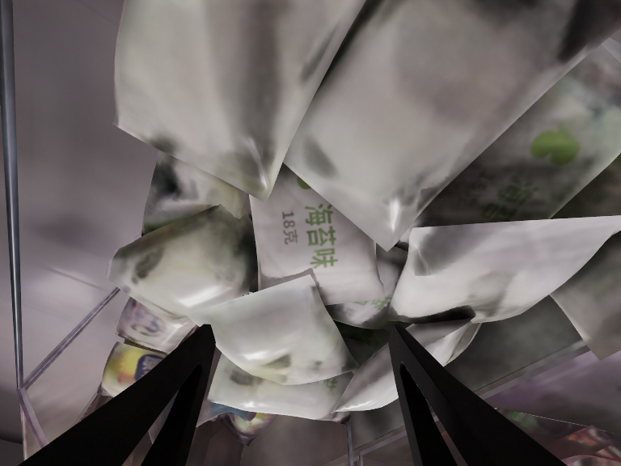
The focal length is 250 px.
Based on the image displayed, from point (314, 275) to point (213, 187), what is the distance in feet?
0.29

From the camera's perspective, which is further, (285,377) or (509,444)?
(285,377)

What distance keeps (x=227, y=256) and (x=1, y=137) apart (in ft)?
4.43

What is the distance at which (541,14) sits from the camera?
0.244ft

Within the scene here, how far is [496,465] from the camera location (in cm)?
5.3

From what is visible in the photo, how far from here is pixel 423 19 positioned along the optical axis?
0.270 feet

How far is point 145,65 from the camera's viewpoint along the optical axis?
0.09 metres

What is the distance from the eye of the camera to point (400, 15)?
3.34 inches

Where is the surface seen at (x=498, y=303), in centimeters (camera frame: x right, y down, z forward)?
(9.1, 3.4, 12.3)

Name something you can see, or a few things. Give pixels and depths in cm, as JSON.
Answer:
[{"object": "white packet", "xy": [476, 281], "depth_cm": 11.1}]

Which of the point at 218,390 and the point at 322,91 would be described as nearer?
the point at 322,91

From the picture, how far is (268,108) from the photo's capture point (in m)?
0.09

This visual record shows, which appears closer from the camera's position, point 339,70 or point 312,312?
point 339,70

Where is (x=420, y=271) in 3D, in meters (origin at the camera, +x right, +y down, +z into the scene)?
(0.050, 0.017, 0.115)

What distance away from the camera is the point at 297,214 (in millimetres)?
135

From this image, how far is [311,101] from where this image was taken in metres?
0.11

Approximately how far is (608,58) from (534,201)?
5.7 cm

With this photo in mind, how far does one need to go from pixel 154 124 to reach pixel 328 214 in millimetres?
89
